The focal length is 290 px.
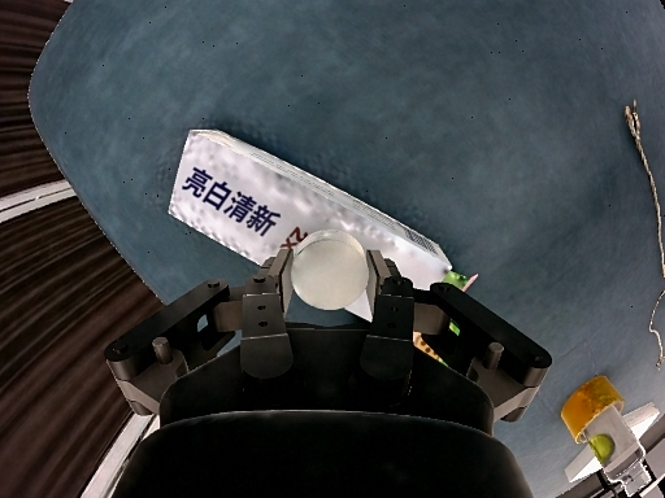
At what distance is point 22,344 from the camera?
0.947ft

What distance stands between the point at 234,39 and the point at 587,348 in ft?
1.581

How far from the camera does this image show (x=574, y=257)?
0.208 meters

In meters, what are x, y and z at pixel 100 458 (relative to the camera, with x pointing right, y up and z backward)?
(-0.391, -0.354, -0.283)

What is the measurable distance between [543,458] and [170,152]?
27.74 inches

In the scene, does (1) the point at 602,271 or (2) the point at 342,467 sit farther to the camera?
(1) the point at 602,271

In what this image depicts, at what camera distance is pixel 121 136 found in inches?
7.91

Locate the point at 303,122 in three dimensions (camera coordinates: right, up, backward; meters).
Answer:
(-0.021, 0.090, -0.192)

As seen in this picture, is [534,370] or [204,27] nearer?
[534,370]

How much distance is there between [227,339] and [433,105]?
194 millimetres

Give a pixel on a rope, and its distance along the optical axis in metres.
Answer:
(639, 148), 0.158 metres

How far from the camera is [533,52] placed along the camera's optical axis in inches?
6.07

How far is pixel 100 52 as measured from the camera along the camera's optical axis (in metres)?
0.171

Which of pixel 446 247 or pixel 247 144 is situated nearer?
pixel 247 144

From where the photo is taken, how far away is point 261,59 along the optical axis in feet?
0.580

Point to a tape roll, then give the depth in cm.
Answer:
(577, 405), 25.0 cm

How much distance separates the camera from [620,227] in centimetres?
19.2

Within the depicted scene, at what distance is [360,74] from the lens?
177 millimetres

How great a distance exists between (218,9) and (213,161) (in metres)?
0.136
